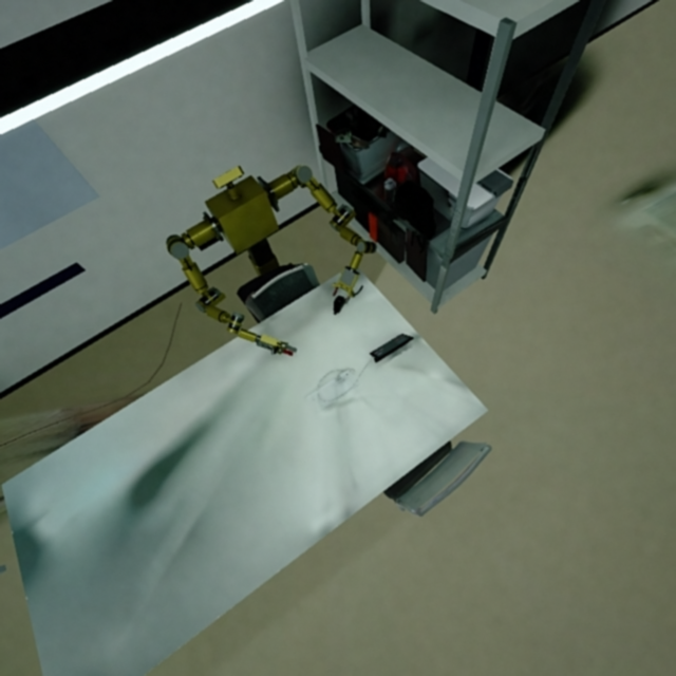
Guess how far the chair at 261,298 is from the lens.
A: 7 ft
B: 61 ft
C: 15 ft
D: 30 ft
A: 7 ft
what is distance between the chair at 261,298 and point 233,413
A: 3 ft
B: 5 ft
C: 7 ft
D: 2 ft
D: 2 ft
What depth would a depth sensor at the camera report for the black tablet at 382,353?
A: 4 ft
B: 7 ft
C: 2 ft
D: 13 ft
B: 7 ft
